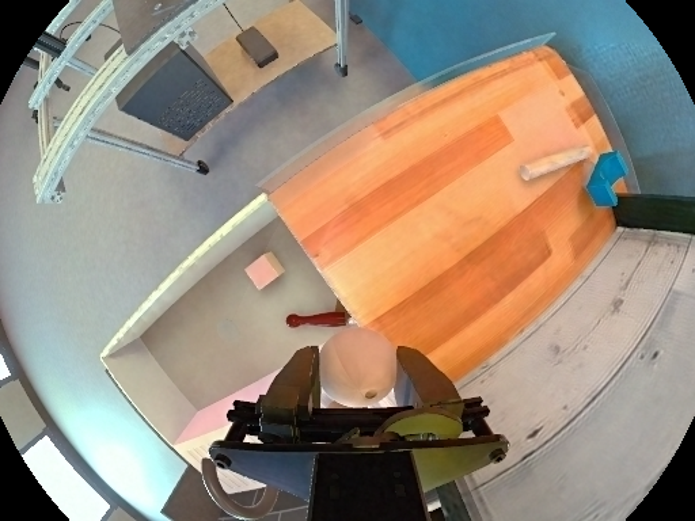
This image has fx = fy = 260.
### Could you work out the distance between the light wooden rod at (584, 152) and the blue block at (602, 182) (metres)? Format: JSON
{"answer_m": 0.042}

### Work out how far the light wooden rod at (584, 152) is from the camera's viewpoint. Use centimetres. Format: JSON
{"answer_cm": 18.3}

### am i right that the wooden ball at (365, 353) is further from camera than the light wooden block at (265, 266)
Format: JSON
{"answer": false}

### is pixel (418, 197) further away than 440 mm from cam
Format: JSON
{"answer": false}

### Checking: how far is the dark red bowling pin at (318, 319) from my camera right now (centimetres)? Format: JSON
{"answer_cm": 29.9}

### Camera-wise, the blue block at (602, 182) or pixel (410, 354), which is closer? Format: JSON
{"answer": "pixel (410, 354)"}

